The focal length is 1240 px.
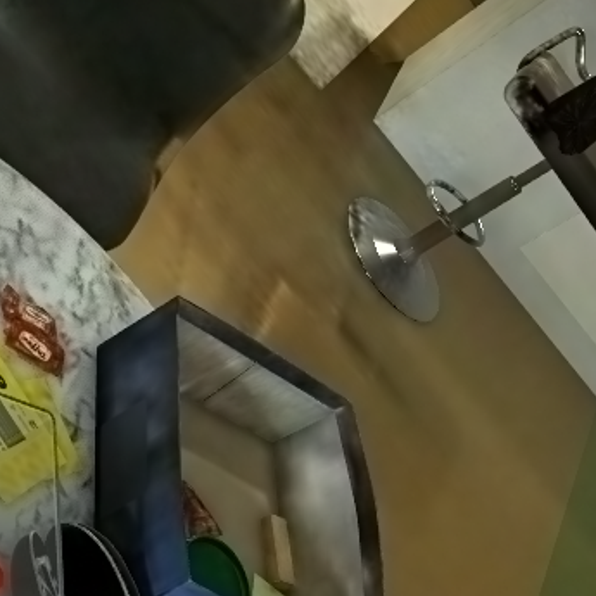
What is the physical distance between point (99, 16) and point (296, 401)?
37.44 inches

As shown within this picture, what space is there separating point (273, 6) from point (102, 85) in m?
0.306

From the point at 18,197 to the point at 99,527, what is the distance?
36.6 cm

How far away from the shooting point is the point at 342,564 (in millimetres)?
1281

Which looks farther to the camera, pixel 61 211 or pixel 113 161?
pixel 113 161

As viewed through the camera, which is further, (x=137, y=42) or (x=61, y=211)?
(x=137, y=42)

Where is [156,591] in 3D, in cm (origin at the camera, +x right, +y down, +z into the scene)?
(-11.8, 24.5, 103.1)

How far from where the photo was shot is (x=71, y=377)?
3.954ft

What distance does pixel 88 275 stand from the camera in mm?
1305

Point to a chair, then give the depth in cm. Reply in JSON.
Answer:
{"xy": [106, 63], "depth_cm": 204.5}

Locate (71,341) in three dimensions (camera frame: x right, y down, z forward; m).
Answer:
(-0.227, 0.043, 1.231)

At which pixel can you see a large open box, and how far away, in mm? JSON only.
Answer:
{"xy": [268, 451], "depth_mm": 1403}

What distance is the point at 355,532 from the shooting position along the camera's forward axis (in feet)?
4.248

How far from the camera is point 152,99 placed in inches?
81.13

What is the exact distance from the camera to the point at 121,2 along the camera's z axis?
2035 mm

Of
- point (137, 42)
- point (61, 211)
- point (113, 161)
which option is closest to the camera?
point (61, 211)

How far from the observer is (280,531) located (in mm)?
1322

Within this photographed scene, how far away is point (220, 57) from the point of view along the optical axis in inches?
80.60

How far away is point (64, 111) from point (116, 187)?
0.144 metres
